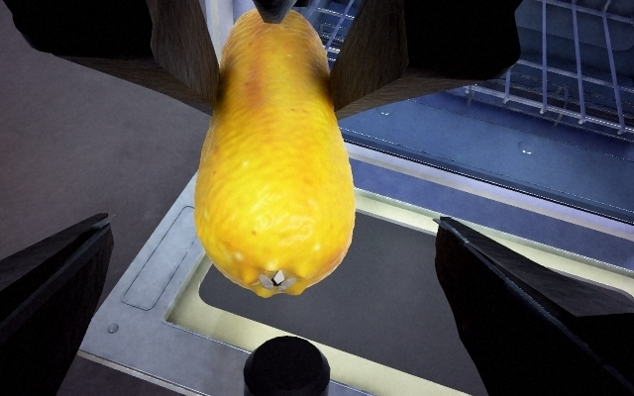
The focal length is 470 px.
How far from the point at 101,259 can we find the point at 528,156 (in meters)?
0.28

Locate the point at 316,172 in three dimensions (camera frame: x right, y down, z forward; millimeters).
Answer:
(0, -7, 127)

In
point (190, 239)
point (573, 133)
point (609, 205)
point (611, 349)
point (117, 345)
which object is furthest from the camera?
point (573, 133)

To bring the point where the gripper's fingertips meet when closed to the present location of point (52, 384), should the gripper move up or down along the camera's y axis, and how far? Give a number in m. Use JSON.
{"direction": "down", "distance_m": 0.031}

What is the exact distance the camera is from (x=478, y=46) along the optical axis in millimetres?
116

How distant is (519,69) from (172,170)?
0.931 ft

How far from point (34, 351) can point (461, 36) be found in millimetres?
120

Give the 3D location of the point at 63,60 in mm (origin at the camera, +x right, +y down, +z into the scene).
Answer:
(-212, -115, 391)

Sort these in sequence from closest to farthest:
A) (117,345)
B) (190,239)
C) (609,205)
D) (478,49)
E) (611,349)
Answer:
1. (611,349)
2. (478,49)
3. (117,345)
4. (190,239)
5. (609,205)

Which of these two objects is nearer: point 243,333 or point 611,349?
point 611,349

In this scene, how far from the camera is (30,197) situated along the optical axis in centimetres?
30.3

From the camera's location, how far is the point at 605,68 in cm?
39.2

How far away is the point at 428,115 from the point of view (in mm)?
333

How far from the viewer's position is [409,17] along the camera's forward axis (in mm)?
116

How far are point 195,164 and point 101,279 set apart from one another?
0.22 meters

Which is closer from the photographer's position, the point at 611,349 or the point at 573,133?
the point at 611,349

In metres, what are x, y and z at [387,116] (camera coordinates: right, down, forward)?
(0.050, -0.057, 0.328)

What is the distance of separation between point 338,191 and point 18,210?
0.26 m

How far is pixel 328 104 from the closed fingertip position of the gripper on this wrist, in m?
0.05

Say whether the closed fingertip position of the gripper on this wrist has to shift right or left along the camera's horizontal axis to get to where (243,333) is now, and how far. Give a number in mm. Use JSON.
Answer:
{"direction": "left", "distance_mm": 23}

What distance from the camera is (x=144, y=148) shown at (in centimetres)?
33.9

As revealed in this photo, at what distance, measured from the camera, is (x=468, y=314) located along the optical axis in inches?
4.74

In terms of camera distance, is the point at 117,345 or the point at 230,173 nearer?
the point at 230,173

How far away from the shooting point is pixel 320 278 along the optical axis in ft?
0.43

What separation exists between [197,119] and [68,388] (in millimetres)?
205

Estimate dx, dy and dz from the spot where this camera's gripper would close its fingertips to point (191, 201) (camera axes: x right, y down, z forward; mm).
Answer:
(-57, -9, 118)

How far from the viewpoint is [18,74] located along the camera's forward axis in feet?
1.23
